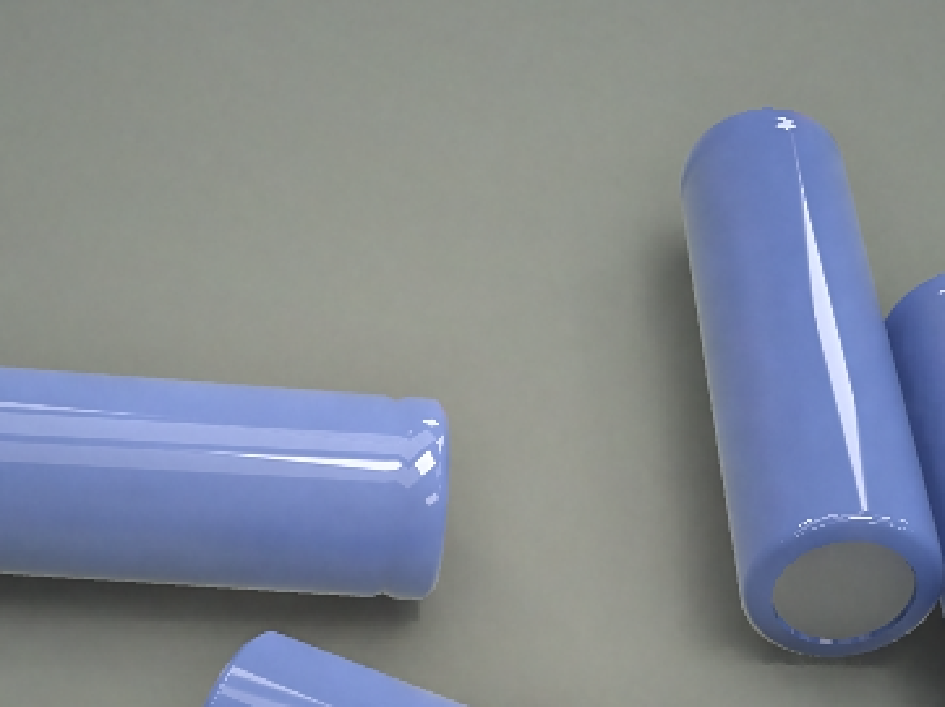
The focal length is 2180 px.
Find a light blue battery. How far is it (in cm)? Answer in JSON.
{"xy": [787, 246], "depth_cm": 21.3}
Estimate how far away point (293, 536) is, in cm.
18.5
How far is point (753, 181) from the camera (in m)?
0.222
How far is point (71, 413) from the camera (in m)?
0.183
